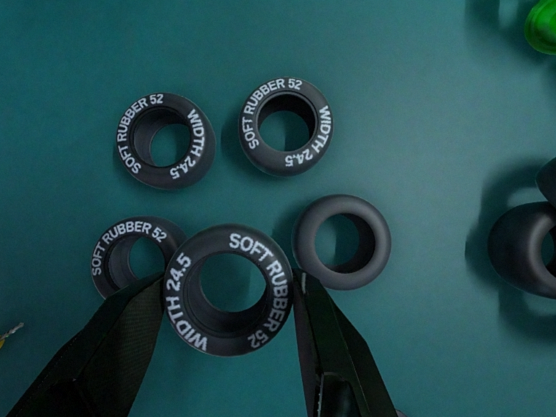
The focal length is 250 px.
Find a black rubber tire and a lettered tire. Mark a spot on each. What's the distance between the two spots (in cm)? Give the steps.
Black rubber tire: at (298, 98), depth ~ 14.0 cm
Lettered tire: at (275, 305), depth ~ 8.8 cm
Gap in the image plane ~ 9.9 cm
Depth gap = 14.0 - 8.8 = 5.2 cm
Distance = sqrt(gap in the image plane**2 + depth gap**2) = sqrt(9.9**2 + 5.2**2) = 11.2 cm
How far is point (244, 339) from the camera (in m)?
0.088
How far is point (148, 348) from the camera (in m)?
0.083
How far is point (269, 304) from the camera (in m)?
0.088
